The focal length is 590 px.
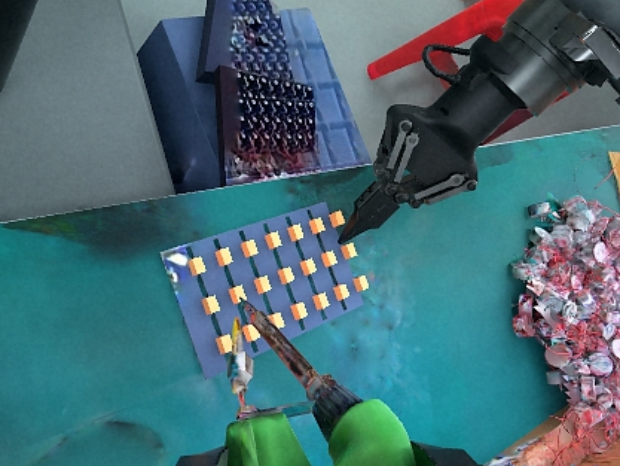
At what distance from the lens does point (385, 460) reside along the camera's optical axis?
195mm

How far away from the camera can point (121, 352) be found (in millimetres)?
391

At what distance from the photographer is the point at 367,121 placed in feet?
5.521

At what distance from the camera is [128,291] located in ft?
1.325

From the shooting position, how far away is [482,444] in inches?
22.38

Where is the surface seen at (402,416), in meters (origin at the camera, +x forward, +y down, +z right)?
(0.519, 0.160, 0.080)

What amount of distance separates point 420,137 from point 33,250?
28.8 centimetres

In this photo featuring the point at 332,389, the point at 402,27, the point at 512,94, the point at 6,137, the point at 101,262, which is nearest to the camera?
the point at 332,389

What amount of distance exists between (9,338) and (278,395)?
0.641 ft

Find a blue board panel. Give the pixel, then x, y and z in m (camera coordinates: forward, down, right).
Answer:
[351, 288], at (0.517, 0.048, 0.036)

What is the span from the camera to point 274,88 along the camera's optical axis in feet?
3.399

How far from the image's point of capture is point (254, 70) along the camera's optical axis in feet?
3.449

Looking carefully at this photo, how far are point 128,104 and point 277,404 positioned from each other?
0.691m

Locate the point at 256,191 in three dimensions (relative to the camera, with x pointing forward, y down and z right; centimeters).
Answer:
(48.6, -3.4, -4.4)

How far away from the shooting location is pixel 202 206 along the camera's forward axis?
453 millimetres

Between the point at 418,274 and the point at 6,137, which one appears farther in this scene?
the point at 6,137

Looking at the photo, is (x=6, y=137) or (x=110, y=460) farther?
(x=6, y=137)

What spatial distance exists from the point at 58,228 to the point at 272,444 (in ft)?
0.813

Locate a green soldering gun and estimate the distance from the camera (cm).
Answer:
(266, 456), 20.4 cm
